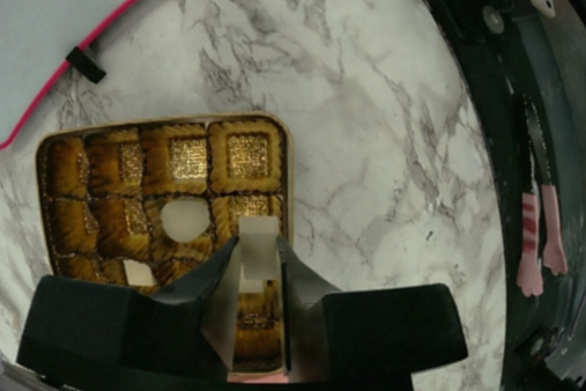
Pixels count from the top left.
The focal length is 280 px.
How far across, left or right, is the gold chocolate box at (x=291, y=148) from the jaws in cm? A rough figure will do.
2 centimeters right.
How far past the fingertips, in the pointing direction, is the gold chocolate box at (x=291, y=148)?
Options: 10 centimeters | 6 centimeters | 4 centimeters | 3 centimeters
4 centimeters
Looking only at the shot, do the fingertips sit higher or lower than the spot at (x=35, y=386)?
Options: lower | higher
higher
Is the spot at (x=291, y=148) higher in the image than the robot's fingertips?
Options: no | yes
yes
